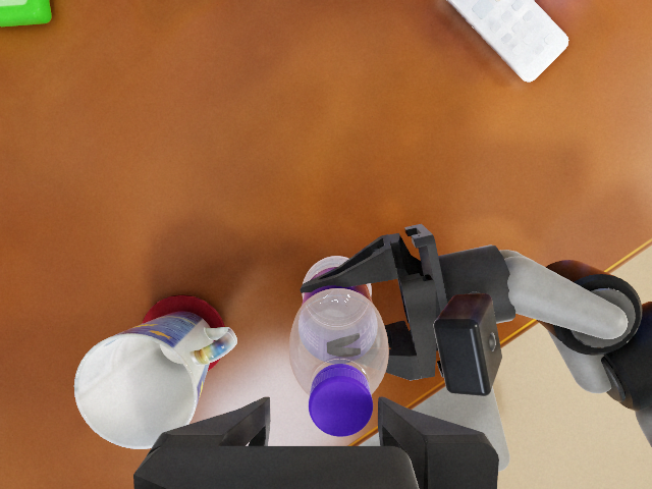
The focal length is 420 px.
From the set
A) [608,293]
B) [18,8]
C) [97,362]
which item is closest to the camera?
[608,293]

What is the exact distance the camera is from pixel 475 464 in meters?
0.113

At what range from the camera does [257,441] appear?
17.2 centimetres

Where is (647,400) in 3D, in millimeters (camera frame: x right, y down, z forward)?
(219, 106, 283)

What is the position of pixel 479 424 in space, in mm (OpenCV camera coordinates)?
(392, 460, 1062)

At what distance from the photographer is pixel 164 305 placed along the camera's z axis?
1.364 feet

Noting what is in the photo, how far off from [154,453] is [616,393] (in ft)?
1.049

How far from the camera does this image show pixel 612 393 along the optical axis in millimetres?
306

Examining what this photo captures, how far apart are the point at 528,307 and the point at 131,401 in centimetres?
32.8

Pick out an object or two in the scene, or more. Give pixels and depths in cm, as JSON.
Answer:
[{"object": "clear water bottle", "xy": [319, 331], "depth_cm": 22.8}, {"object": "white remote control", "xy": [534, 34], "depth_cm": 36.3}]

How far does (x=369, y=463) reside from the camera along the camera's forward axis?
0.345 feet

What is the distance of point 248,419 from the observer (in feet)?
0.471

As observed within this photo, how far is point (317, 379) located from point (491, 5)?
1.145ft

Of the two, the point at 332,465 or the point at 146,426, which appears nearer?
the point at 332,465

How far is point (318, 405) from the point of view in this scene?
0.190 m

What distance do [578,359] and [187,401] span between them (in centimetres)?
31.1

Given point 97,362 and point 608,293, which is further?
point 97,362

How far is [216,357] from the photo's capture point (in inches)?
12.36
